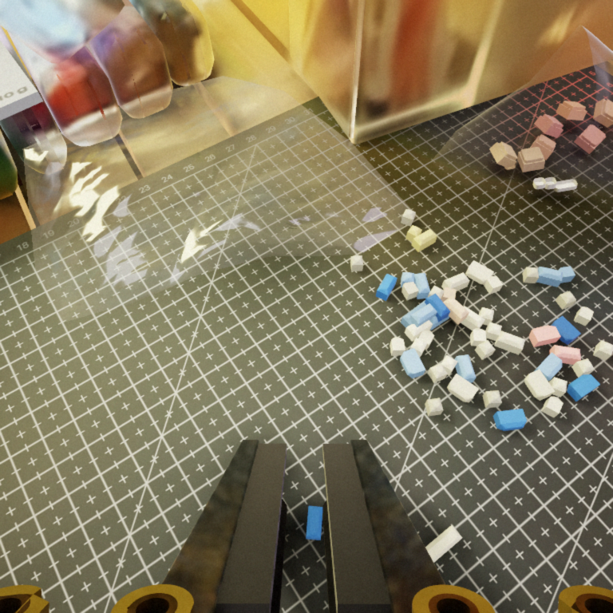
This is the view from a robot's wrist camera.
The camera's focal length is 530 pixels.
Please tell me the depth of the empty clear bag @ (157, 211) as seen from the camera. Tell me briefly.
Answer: About 187 mm.
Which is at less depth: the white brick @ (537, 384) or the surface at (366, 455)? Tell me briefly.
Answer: The surface at (366, 455) sits closer.
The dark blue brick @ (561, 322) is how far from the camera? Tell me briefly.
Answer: The depth is 176 mm.
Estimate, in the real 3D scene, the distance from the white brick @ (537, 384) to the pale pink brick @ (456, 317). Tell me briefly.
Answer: 32 mm or so.
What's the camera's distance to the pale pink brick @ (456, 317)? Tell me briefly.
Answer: Roughly 174 mm from the viewpoint.
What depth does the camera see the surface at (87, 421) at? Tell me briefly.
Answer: Roughly 163 mm.
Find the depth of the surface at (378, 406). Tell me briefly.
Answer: The depth is 165 mm.
